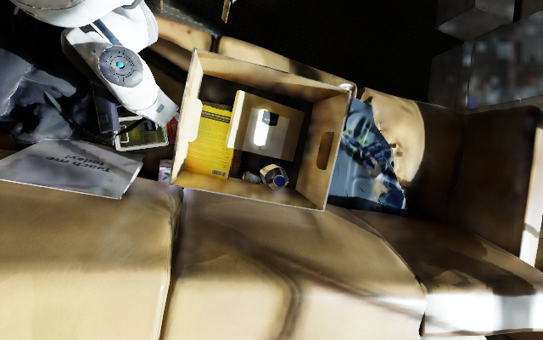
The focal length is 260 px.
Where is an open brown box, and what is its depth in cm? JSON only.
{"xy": [311, 163], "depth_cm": 82.0}
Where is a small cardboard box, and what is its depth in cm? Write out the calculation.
Location: (271, 129)
Edges: (258, 153), (271, 101)
Size in pixels = √((271 - 258)² + (153 - 101)²) = 54 px
Actual size ≈ 15.8 cm
Distance = focal length · actual size / size in pixels = 260 · 15.8 / 54 = 76.1 cm
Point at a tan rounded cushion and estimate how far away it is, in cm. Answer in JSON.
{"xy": [420, 138], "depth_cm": 107.1}
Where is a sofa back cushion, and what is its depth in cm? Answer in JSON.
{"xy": [502, 296], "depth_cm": 70.2}
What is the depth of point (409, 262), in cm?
71.6
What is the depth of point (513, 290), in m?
0.721
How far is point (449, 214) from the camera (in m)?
1.215
